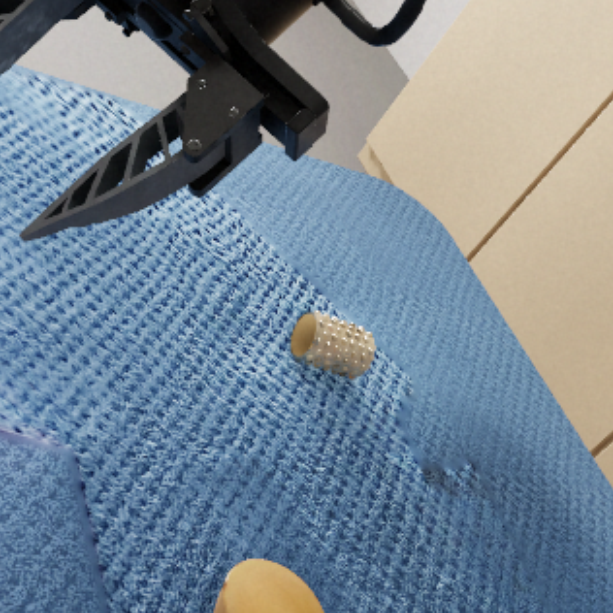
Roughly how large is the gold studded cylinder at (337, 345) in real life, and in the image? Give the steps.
True size ~ 3.9 cm
Edge pixels: (293, 331), (374, 358)
Size in the image = sqrt((374 - 293)**2 + (358 - 331)**2) = 85 px
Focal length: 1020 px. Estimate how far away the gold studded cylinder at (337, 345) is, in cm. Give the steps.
Depth = focal length * true size / size in the image = 1020 * 3.9 / 85 = 46.8 cm
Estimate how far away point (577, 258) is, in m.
2.014
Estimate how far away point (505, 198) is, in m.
2.205
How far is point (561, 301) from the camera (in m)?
2.024
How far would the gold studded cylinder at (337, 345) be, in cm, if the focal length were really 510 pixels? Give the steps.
Depth = focal length * true size / size in the image = 510 * 3.9 / 85 = 23.4 cm
